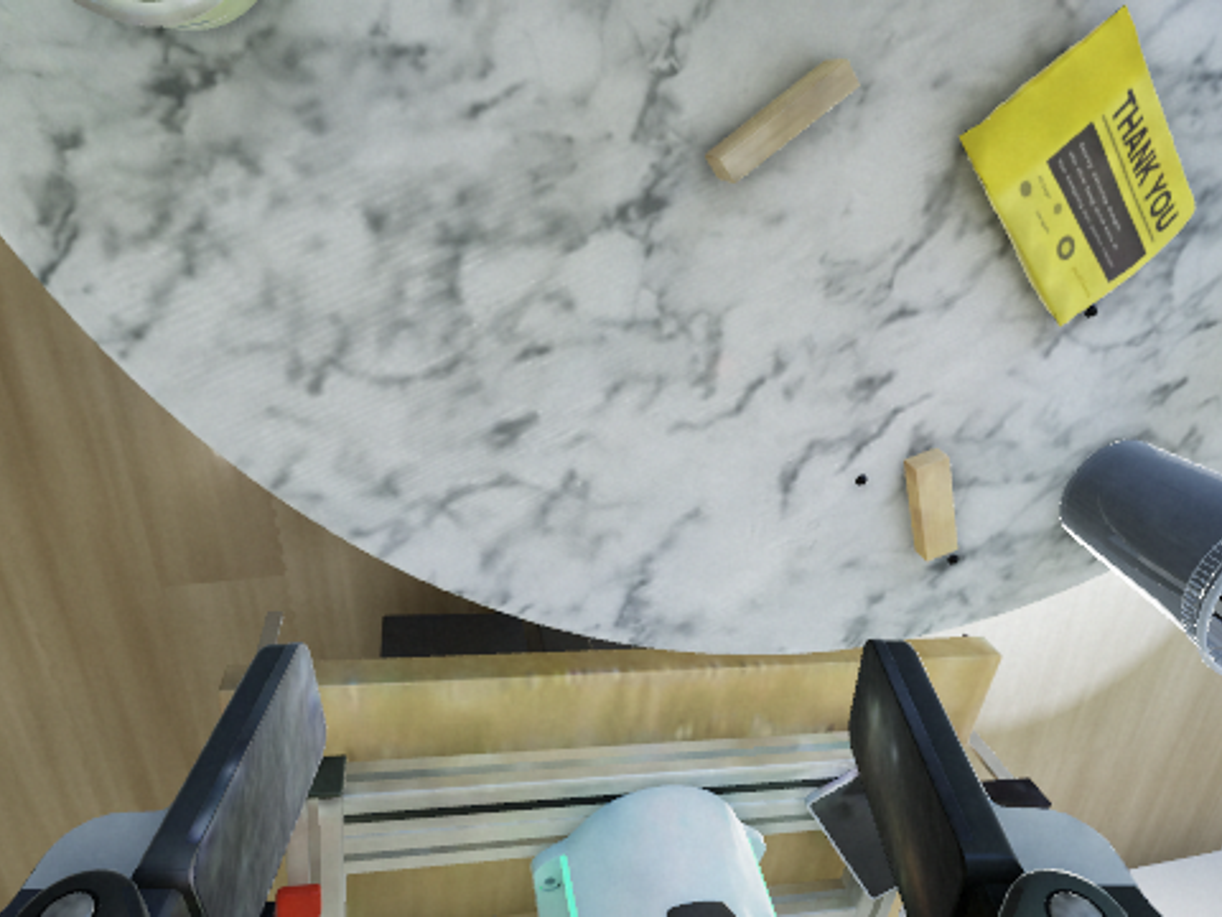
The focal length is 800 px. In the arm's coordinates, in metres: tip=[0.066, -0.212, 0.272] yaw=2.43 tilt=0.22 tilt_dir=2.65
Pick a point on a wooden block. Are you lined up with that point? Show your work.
Wooden block: pixel (752, 143)
Spot straight below the gripper: (473, 257)
Error right in the picture ≈ 0.136 m
Error up in the picture ≈ 0.054 m
Picture right, in the arm's axes = (cos(yaw), sin(yaw)) = (cos(2.43), sin(2.43)) = (-0.757, 0.653)
Picture up, in the arm's axes = (-sin(yaw), cos(yaw)) = (-0.653, -0.757)
Move = error right · picture right + error up · picture up = 0.136 · (-0.757, 0.653) + 0.054 · (-0.653, -0.757) = (-0.138, 0.048) m
New position = tip + move = (0.066, -0.212) + (-0.138, 0.048) = (-0.072, -0.164) m
Distance to move = √((-0.138)² + 0.048²) = 0.146 m
Lined up (within 0.02 m)? 0.146 ≥ 0.02, so no
